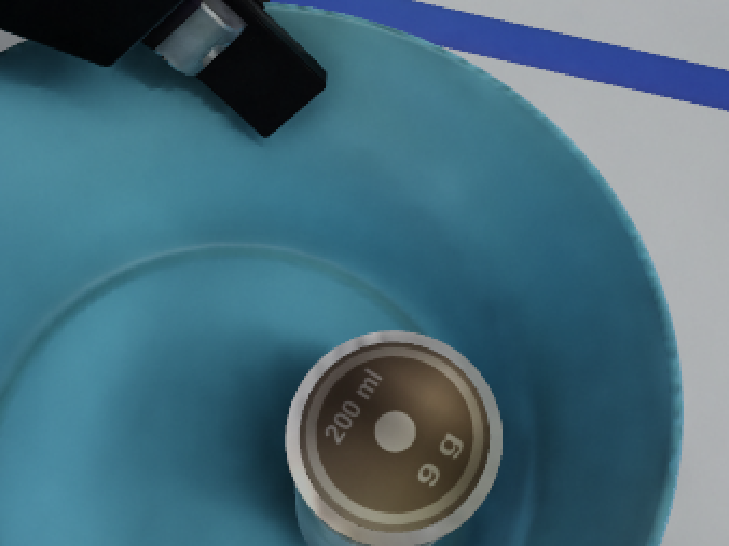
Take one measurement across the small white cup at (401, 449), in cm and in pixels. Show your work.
True span ~ 4.3 cm
Endpoints: (289, 469), (502, 433)
Span in pixels = sqrt((502 - 289)**2 + (469 - 433)**2) = 216 px
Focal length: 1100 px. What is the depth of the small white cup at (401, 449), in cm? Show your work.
Depth = focal length * true span / span in pixels = 1100 * 4.3 / 216 = 21.9 cm
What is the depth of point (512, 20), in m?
0.50
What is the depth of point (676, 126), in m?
0.47
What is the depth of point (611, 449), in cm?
21.8
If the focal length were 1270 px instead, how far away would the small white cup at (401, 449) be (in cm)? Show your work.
Depth = focal length * true span / span in pixels = 1270 * 4.3 / 216 = 25.3 cm
